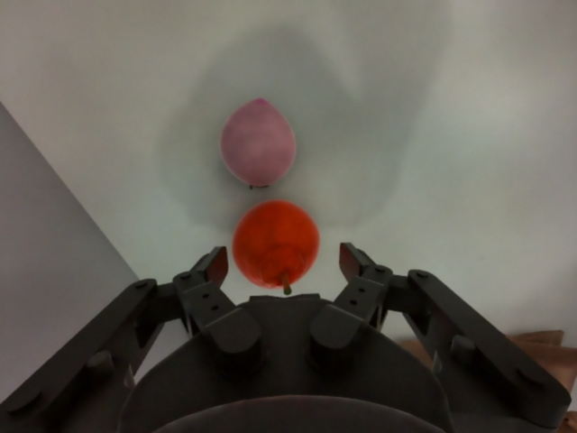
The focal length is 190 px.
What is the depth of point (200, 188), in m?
0.20
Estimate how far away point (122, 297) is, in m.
0.08
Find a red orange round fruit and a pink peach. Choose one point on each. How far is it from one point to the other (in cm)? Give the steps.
Red orange round fruit: at (268, 232), depth ≈ 15.0 cm
Pink peach: at (250, 152), depth ≈ 13.9 cm
Difference in the image plane ≈ 6.0 cm
Depth difference = 15.0 - 13.9 = 1.1 cm
Straight-line distance = √(difference in the image plane² + depth difference²) = √(6.0² + 1.1²) = 6.1 cm
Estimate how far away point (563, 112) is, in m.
0.20
